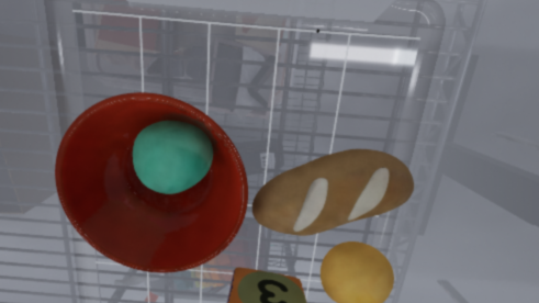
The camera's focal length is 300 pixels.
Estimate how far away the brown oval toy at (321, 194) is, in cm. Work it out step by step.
True size ~ 13.7 cm
Endpoints: (252, 215), (408, 168)
Apparent size = sqrt((408 - 252)**2 + (215 - 168)**2) = 163 px
Distance = focal length * true size / apparent size = 300 * 13.7 / 163 = 25.2 cm
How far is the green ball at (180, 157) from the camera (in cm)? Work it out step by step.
True size ~ 6.3 cm
Endpoints: (133, 157), (212, 157)
Apparent size = 212 - 133 = 79 px
Distance = focal length * true size / apparent size = 300 * 6.3 / 79 = 23.9 cm
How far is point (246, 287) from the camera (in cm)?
29.7
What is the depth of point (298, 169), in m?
0.262
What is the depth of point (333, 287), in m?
0.276
